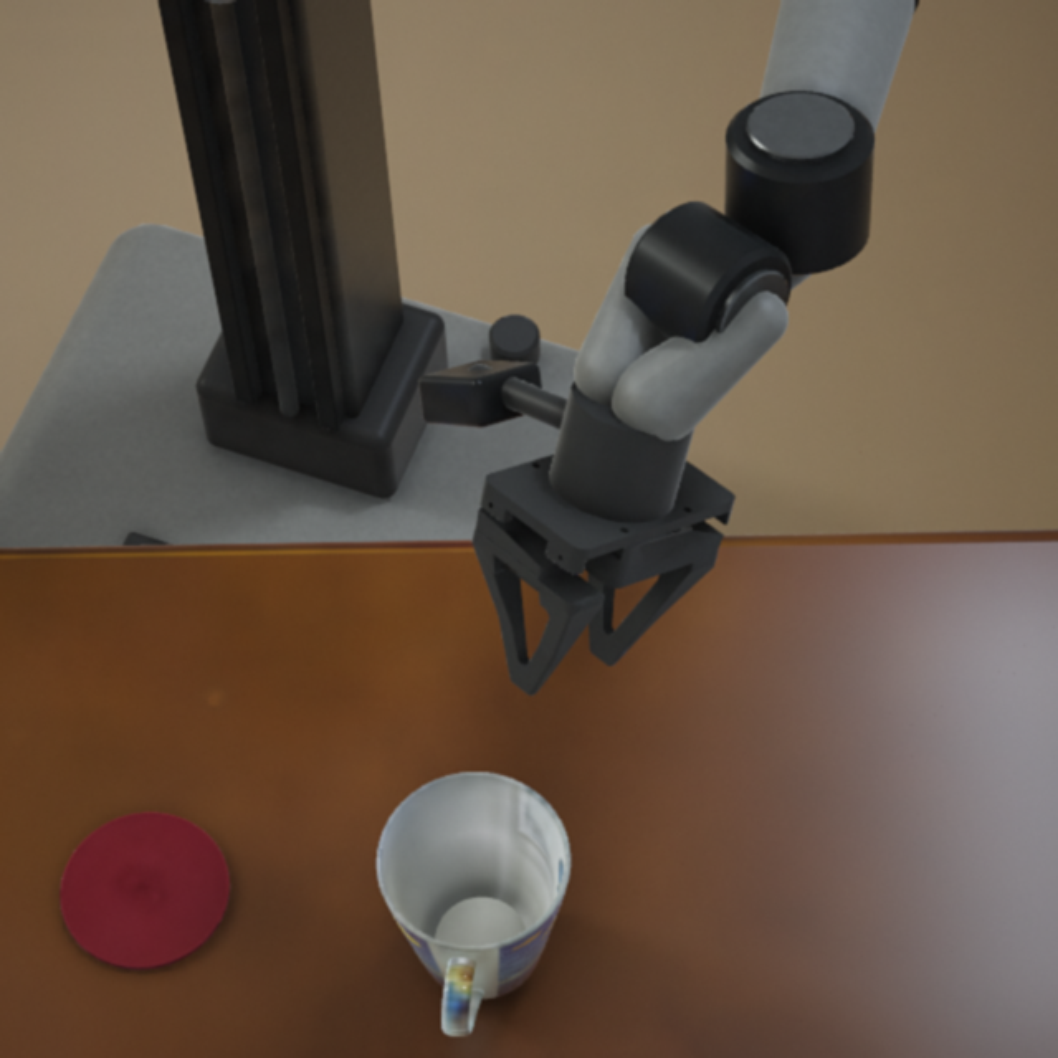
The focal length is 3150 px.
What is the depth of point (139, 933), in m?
1.609
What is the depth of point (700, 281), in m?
1.329
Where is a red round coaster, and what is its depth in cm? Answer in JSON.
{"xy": [138, 918], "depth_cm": 161.3}
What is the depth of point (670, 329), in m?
1.348
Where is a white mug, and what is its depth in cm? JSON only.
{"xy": [473, 936], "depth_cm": 160.2}
